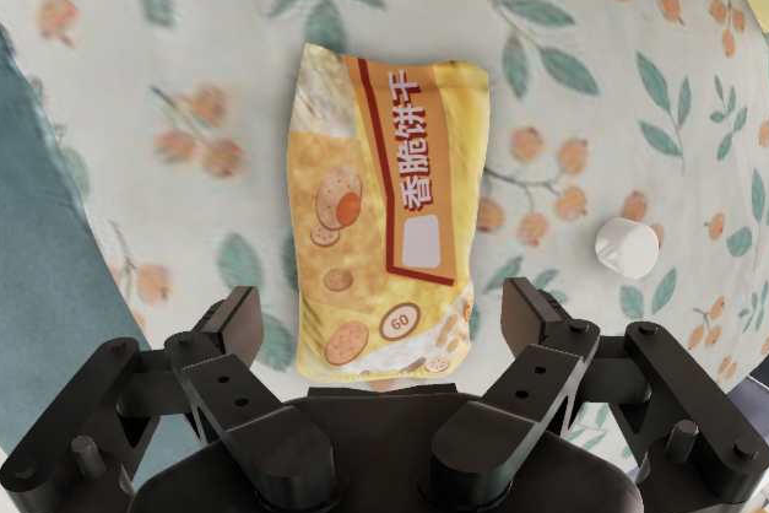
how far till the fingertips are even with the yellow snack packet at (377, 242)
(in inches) 1.7 inches
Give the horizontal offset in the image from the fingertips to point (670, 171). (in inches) right: 7.4 inches
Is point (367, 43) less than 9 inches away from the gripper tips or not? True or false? true
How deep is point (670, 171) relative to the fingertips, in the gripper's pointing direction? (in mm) 93 millimeters
